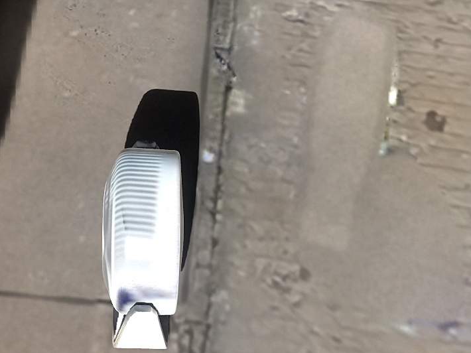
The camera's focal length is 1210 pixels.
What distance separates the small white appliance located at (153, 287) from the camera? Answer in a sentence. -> It's 46.3 inches away.
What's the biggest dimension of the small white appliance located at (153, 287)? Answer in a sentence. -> I make the small white appliance located at (153, 287) about 8.6 inches.
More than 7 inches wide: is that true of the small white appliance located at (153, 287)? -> no
